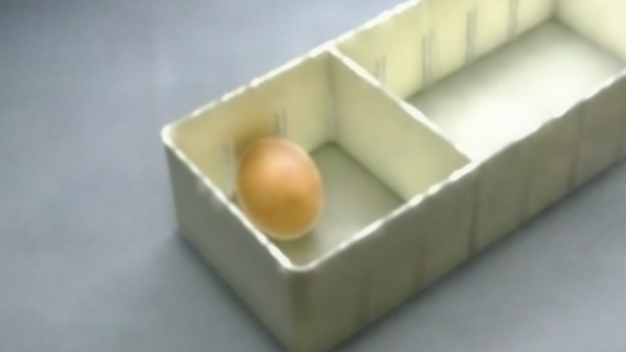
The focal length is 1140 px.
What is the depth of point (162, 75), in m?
0.707
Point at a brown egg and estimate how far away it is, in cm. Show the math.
Position in the image: (284, 173)
Edges: (278, 139), (278, 236)
Apparent size = 236 - 139 = 97 px
True size ≈ 5.1 cm
Distance = focal length × true size / apparent size = 1140 × 5.1 / 97 = 59.9 cm
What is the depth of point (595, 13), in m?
0.693
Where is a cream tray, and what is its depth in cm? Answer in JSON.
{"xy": [523, 37], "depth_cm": 71.1}
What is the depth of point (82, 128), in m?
0.674
